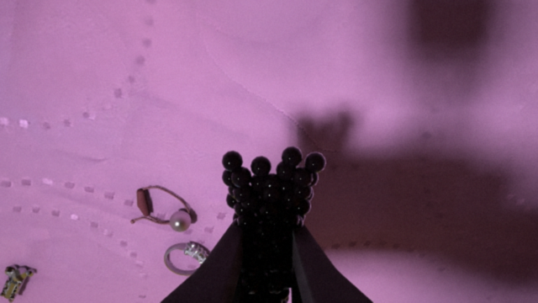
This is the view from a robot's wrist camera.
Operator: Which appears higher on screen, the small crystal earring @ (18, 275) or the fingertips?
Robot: the fingertips
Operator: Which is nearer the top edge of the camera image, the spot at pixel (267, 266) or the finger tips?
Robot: the finger tips
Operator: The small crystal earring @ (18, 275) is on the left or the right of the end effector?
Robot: left
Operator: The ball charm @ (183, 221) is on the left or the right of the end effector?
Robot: left
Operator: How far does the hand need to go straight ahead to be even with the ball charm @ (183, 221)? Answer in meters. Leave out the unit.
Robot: 0.043
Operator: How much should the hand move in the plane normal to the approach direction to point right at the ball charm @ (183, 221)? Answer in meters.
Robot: left: 0.039 and down: 0.033
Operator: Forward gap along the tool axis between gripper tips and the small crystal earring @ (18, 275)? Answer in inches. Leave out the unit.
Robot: 1.8
